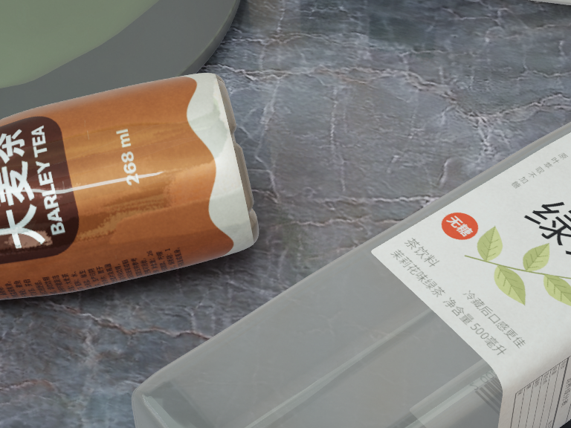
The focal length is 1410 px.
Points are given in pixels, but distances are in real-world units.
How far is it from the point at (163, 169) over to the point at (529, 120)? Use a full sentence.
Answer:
The vector from the point at (163, 169) to the point at (529, 120) has a length of 15 centimetres.
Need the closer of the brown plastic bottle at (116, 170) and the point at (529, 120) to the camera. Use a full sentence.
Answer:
Of the point at (529, 120) and the brown plastic bottle at (116, 170), the one nearer the lens is the brown plastic bottle at (116, 170).
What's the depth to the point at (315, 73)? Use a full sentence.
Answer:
The point at (315, 73) is at a depth of 52 centimetres.
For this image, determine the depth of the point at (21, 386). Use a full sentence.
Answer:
The z-distance from the camera to the point at (21, 386) is 43 centimetres.
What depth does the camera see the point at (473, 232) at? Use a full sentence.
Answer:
The z-distance from the camera to the point at (473, 232) is 39 centimetres.
